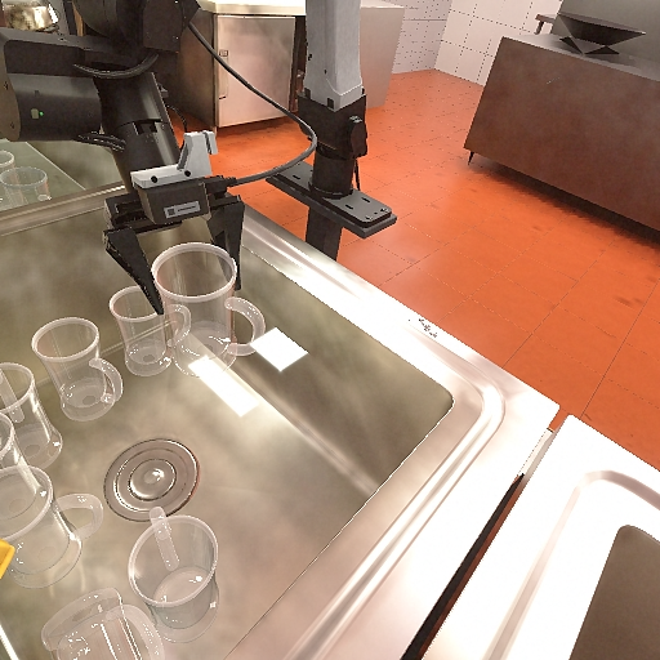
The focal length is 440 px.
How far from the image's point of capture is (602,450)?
407 millimetres

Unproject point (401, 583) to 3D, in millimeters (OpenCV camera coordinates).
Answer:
(49, 172, 300)

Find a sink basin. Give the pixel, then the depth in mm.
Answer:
(312, 325), 547 mm

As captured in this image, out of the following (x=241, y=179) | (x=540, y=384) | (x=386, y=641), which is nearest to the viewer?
(x=386, y=641)

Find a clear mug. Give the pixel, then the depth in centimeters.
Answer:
[205, 268], 44.1 centimeters

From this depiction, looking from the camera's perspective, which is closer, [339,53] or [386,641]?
[386,641]

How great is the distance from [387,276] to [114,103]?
1691 mm

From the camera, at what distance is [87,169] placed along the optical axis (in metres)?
0.795

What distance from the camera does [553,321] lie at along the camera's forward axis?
1935mm

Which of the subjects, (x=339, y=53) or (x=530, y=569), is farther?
(x=339, y=53)

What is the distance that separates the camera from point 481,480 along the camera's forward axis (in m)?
0.367

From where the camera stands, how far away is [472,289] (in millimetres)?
2024

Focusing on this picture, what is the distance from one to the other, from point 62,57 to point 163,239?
380 mm

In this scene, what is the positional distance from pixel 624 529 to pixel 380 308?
0.991ft

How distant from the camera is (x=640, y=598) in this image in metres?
0.395

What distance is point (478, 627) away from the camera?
0.288 metres

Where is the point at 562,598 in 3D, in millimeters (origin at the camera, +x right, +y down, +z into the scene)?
(166, 191, 315)

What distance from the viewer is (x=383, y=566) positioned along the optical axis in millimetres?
308

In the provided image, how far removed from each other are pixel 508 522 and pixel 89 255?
1.961ft
